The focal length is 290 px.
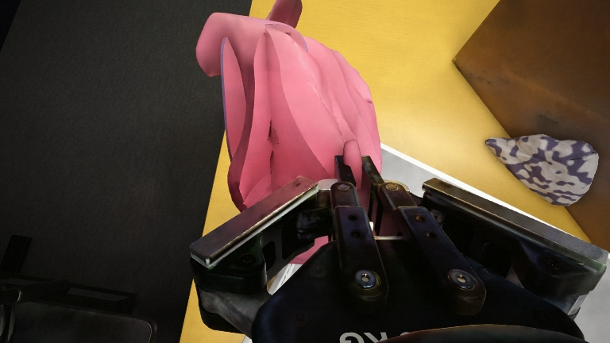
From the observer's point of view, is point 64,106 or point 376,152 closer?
point 376,152

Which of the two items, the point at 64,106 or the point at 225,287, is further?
the point at 64,106

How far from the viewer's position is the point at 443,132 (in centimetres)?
51.3

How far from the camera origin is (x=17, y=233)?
1178 mm

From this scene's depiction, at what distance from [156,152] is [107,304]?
603 mm

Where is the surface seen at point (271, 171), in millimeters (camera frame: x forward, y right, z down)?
(195, -23, 0)

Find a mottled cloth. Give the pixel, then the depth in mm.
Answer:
[572,175], 413 mm

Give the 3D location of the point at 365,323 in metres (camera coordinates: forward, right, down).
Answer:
(0.073, 0.015, 0.038)

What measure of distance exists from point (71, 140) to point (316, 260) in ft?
5.18

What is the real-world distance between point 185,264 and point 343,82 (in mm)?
1141

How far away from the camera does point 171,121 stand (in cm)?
130.3

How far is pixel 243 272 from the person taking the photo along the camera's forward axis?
8.3 cm

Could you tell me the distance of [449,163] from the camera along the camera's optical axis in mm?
499

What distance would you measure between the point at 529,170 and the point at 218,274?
0.54 m

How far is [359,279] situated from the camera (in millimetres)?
76

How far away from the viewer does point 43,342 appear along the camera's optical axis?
407mm

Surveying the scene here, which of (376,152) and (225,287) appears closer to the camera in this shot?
(225,287)

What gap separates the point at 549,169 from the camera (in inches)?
16.99
